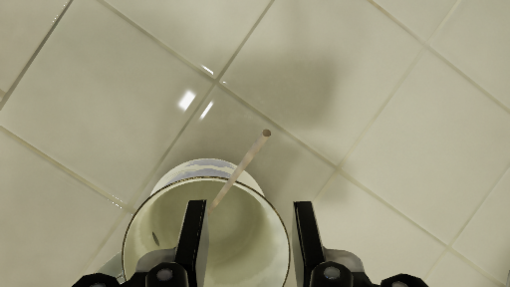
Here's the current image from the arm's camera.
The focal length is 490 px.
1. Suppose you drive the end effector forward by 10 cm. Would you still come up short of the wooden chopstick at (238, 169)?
Nope.
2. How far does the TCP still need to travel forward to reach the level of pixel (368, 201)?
16.0 cm.
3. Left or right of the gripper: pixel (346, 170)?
Right.
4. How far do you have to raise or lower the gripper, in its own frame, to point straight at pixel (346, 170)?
Down 7.2 cm.
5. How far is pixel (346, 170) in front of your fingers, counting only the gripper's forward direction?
16.6 cm.
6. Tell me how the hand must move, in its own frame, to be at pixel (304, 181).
Right 3.9 cm, down 7.8 cm, forward 16.0 cm.
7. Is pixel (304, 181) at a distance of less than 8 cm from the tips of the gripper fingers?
Nope.
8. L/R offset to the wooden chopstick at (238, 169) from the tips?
Left 0.6 cm.
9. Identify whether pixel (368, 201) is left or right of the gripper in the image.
Right.
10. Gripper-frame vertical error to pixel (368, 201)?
Down 9.5 cm.
